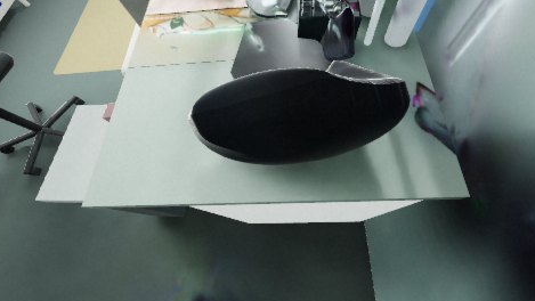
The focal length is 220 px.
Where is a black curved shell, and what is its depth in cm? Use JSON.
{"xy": [267, 100], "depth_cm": 27.9}
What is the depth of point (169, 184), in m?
0.438
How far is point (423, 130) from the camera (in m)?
0.431
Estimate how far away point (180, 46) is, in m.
0.582
